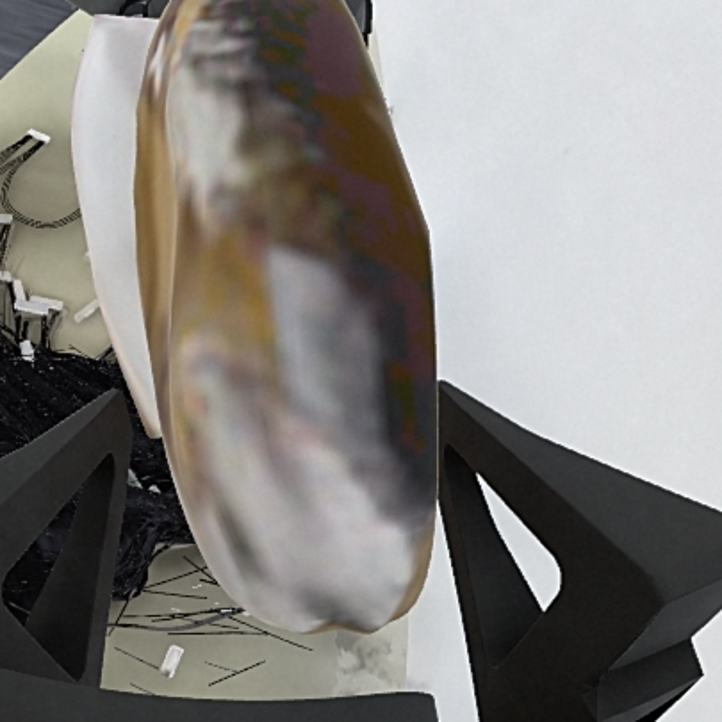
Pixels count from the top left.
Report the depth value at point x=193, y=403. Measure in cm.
Estimated at 7.4 cm.
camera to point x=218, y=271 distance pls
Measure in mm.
Somewhere near 75 mm.
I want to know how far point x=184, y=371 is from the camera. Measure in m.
About 0.074 m from the camera.
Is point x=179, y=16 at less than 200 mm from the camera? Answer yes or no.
yes
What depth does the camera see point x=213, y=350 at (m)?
Roughly 0.074 m.
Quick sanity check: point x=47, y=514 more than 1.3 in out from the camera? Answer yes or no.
yes
